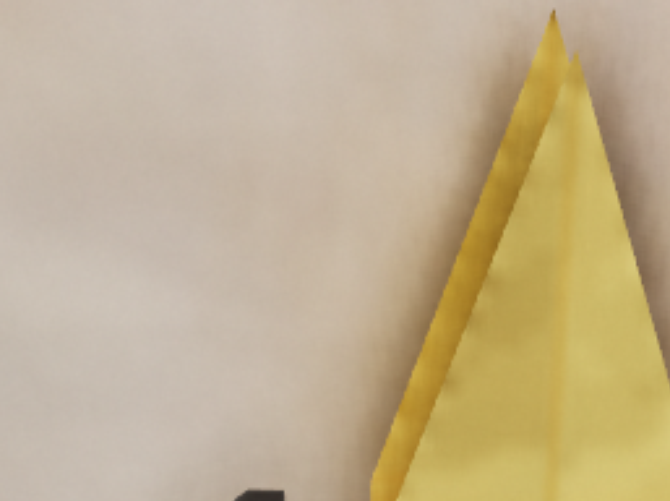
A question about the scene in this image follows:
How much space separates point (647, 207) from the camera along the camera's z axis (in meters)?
0.14

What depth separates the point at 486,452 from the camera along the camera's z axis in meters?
0.13

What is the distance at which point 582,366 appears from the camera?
0.415 feet

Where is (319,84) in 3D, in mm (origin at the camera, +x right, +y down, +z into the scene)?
(-1, -13, 130)

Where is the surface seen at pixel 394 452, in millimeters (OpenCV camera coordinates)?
(5, 17, 140)

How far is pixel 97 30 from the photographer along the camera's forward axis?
12.8cm

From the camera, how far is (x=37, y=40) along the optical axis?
0.13 m

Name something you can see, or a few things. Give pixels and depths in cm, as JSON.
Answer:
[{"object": "yellow paper crane", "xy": [530, 361], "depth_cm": 12.6}]

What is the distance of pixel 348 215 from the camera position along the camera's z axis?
0.14 m

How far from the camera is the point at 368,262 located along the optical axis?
5.37 inches

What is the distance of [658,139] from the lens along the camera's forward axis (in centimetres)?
13.2
